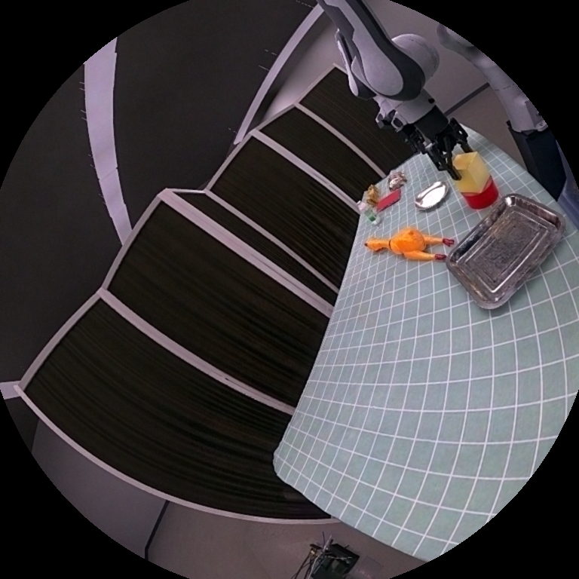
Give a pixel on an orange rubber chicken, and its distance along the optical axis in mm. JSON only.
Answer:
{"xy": [413, 247], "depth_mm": 449}

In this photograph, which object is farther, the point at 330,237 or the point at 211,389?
the point at 330,237

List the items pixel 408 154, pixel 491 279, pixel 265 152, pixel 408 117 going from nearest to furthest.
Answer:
pixel 491 279 < pixel 408 117 < pixel 265 152 < pixel 408 154

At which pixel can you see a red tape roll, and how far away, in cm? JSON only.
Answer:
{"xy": [488, 188], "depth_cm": 28.0}

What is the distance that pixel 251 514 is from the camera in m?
0.425

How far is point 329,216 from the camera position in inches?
47.04

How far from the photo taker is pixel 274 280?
823 mm

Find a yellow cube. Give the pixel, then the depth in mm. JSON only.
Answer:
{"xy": [472, 171], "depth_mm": 278}

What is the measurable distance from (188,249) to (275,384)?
26.10 inches

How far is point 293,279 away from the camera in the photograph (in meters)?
0.858

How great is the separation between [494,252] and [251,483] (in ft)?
3.188

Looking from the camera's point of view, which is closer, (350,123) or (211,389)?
(211,389)

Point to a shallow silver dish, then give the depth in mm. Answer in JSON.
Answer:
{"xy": [439, 189], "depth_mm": 509}

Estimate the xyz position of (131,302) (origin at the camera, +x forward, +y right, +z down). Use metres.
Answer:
(0.666, -0.619, 0.052)

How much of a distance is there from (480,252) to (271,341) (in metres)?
0.761

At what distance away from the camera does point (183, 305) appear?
0.730 metres

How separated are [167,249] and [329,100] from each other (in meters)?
1.504

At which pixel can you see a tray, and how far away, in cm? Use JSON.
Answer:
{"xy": [525, 255], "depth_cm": 19.1}

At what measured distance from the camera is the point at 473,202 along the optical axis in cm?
33.3

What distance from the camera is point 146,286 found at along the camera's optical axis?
0.682 meters

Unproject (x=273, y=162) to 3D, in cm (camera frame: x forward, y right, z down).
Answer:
(107.7, -9.5, -74.2)

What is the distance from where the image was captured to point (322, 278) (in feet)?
4.435
